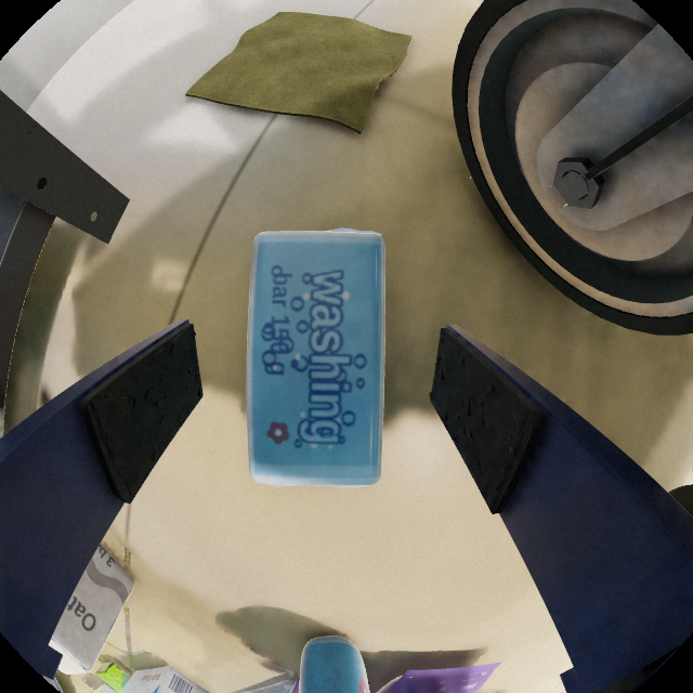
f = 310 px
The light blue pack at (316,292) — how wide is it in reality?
4.9 cm
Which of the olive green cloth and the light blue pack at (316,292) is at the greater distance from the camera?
The olive green cloth
